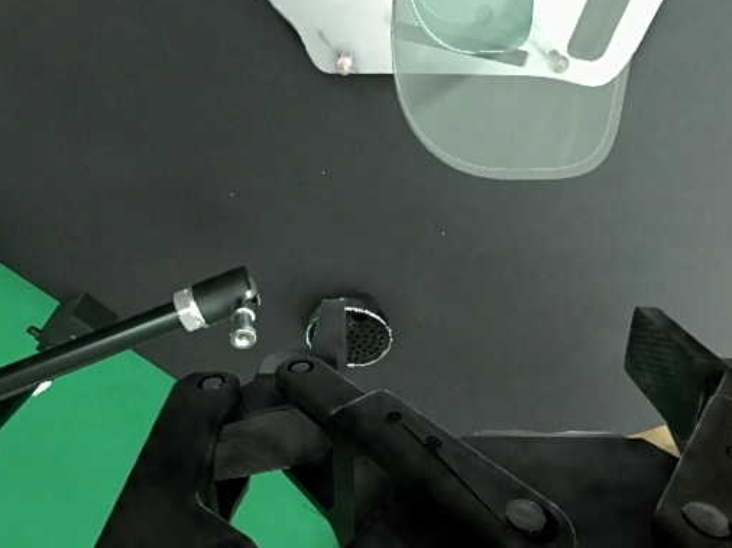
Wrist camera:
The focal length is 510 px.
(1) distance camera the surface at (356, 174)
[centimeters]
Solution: It's 44.9 cm away.
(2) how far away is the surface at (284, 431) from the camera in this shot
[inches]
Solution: It's 4.3 in away.
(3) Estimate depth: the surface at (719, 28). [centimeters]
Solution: It's 36.0 cm away.
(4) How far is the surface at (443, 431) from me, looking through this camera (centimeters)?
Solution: It's 8.5 cm away.
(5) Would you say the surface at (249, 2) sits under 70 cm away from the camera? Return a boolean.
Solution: True
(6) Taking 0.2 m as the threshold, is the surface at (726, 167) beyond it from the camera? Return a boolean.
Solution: True
